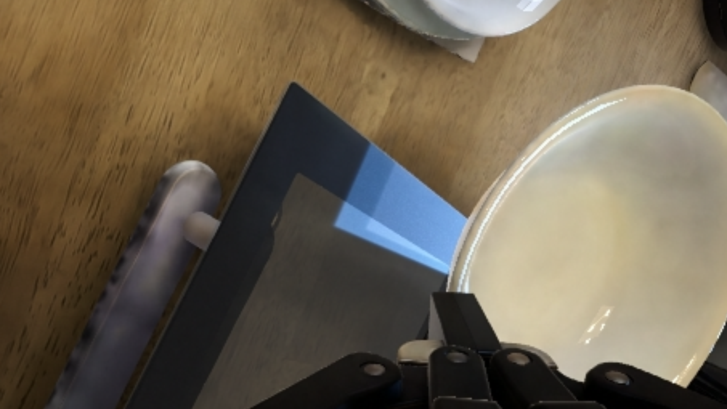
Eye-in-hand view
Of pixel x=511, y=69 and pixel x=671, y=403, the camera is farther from pixel x=511, y=69.
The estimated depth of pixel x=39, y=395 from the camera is 23.5 cm.
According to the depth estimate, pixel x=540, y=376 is 11.7 cm from the camera.
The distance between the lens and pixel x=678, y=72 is 45.4 cm.
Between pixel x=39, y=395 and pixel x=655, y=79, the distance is 43.7 cm.
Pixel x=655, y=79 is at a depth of 43.9 cm.
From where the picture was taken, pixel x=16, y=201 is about 21.7 cm away.
